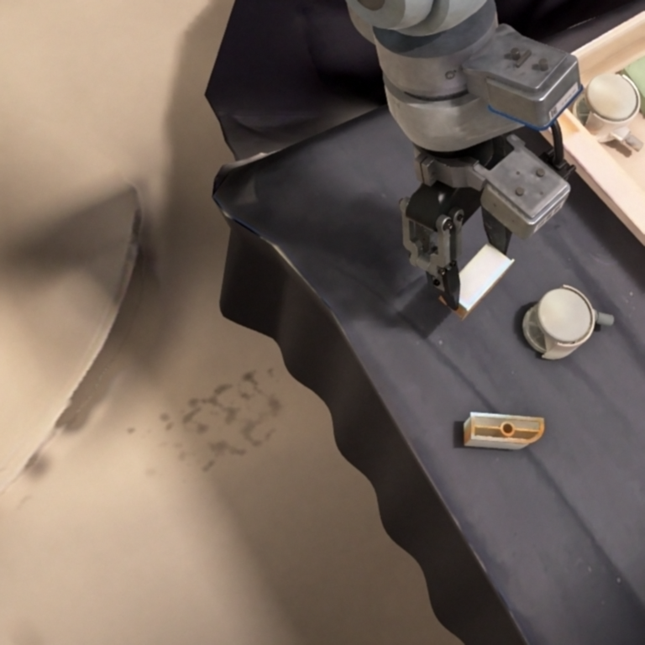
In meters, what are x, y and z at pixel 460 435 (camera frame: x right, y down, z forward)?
(0.104, 0.085, 1.058)

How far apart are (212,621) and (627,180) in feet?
1.943

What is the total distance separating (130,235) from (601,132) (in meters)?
0.553

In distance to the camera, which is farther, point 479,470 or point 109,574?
point 109,574

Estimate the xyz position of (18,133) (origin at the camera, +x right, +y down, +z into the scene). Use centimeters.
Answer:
(-32.6, -20.2, 150.3)

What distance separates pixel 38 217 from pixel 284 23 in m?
0.327

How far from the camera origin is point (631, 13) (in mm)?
1226

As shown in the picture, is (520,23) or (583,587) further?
(520,23)

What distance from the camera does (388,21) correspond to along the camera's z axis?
0.792 metres

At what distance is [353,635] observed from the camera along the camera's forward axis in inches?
54.59

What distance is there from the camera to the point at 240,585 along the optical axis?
1.383 meters

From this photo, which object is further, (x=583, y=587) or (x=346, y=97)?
(x=346, y=97)

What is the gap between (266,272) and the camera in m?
1.178

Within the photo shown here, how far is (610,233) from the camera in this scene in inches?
45.03

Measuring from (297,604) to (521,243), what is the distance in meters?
0.468

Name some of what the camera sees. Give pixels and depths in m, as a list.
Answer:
- white caster wheel (543,332): 1.065 m
- white block (478,275): 1.029 m

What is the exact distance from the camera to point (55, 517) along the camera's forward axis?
137.3 cm

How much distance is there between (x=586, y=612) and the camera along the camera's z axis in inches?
40.49
